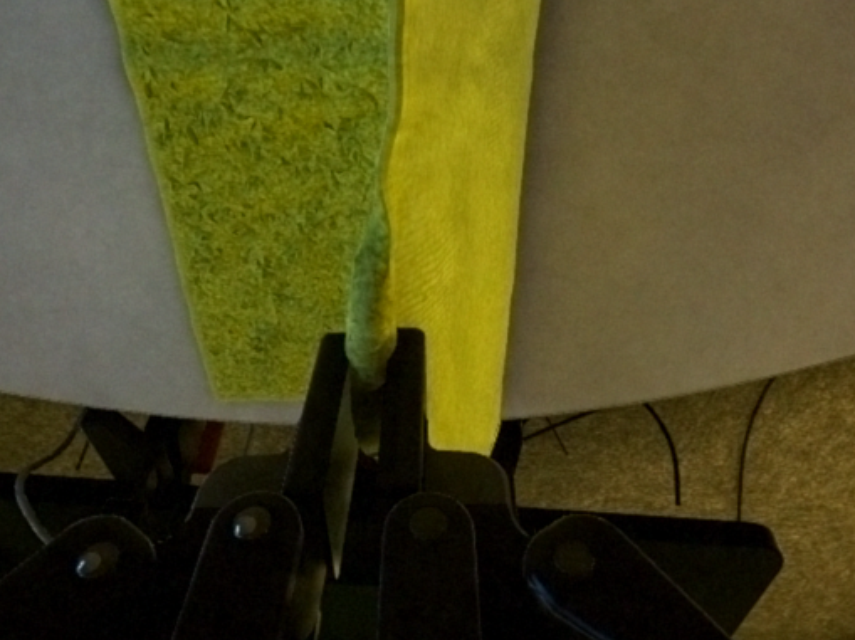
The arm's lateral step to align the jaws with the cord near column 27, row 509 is 23 cm left.
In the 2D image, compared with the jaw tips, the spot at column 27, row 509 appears lower.
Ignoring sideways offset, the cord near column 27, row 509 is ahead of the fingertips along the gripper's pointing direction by 14 cm.
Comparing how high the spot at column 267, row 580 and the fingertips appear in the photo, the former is lower.
